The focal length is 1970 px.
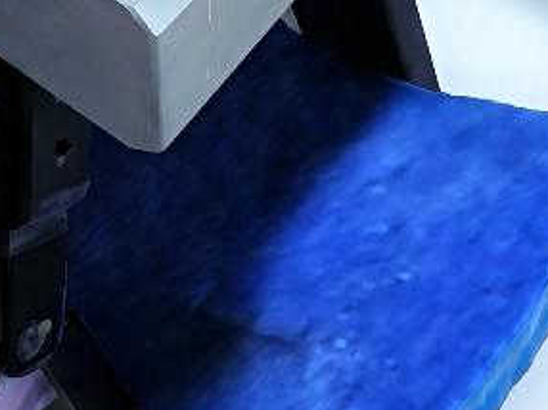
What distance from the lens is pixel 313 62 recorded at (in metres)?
0.31

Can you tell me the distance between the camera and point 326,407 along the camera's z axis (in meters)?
0.28

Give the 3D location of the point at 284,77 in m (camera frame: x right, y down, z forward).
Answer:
(0.002, -0.020, 0.314)

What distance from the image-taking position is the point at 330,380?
0.916ft

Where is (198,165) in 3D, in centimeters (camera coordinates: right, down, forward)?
(-1.2, -0.6, 30.8)

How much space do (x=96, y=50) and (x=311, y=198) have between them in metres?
0.18

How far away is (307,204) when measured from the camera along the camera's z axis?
11.73 inches

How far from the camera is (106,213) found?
30.8cm

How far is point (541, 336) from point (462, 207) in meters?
0.02

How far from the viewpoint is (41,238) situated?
0.817 feet

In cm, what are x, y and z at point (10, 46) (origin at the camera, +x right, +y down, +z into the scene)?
(-1.7, -1.0, 12.6)

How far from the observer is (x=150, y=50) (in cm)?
11.1

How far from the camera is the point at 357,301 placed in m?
0.28

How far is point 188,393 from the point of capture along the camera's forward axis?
0.935 ft

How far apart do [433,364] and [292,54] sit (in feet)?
0.21
